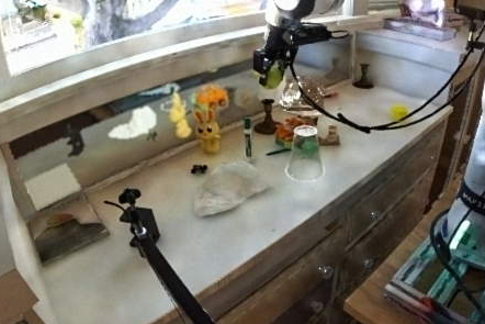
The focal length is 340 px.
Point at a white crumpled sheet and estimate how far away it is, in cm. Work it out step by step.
Position in the image: (217, 197)
Endpoints: (194, 204), (256, 169)
Size in pixels = √((256 − 194)² + (204 − 169)²) = 71 px
True size ≈ 15.8 cm
Distance from the camera = focal length × true size / size in pixels = 340 × 15.8 / 71 = 75.7 cm
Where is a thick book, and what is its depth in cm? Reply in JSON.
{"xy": [418, 30], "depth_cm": 126.9}
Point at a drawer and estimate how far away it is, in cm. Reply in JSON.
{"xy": [357, 211], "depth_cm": 87.8}
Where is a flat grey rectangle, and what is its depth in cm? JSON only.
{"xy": [59, 236], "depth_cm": 62.1}
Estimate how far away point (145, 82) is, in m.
0.79
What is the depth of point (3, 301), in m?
0.29
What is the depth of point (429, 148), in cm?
115.8
